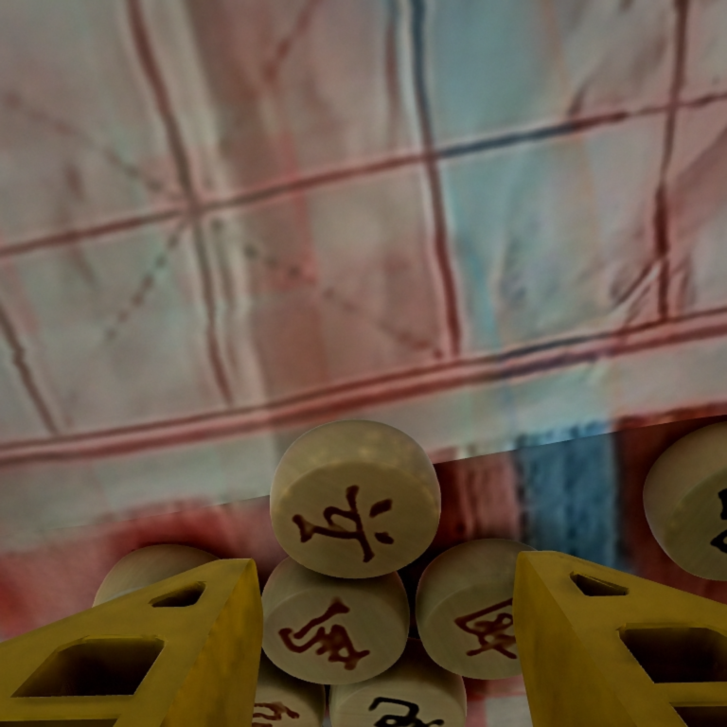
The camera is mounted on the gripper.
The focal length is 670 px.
> Is it more than 8 cm from the camera to the surface at (x=368, y=612)?
Yes.
> Assess if the surface at (x=273, y=665) is at a larger distance from the camera than the surface at (x=703, y=647).
Yes.
> distance from camera to the surface at (x=180, y=628)? A rough figure will do. Reply in plain English.
Somewhere near 7 cm.
